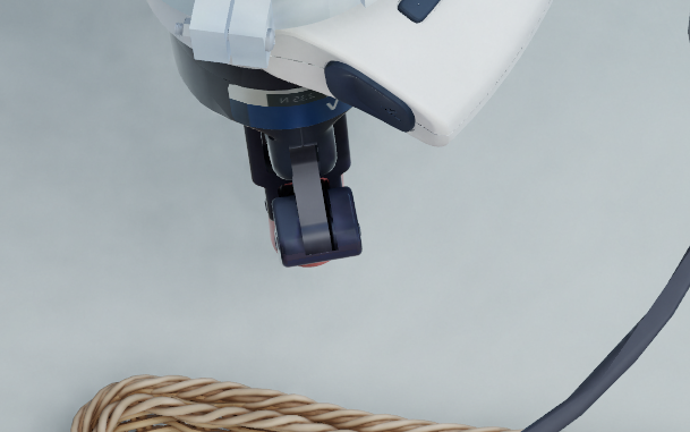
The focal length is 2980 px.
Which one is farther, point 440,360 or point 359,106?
point 440,360

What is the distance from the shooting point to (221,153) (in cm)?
125.1

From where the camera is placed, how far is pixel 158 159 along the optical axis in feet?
4.104

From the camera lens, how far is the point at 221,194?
4.080ft

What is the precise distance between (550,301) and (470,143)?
0.257 ft

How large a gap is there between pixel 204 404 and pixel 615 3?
0.273 metres

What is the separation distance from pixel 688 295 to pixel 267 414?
19.4 centimetres

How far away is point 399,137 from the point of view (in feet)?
4.106

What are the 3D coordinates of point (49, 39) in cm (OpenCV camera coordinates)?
(-12.7, -7.6, 127.6)

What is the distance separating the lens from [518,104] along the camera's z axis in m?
1.256

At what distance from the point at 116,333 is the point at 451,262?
141mm

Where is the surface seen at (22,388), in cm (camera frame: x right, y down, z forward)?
(-13.1, 7.0, 121.1)

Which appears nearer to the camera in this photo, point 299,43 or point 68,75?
point 299,43

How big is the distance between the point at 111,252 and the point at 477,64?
37.4 centimetres

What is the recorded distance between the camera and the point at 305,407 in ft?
3.719

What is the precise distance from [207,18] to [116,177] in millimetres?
393

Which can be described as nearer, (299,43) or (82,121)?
(299,43)

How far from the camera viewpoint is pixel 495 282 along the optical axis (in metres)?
1.223

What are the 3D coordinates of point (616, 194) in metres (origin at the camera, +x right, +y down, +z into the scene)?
(0.113, -0.009, 1.238)

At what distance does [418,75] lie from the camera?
2.910 ft

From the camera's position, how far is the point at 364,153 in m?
1.249
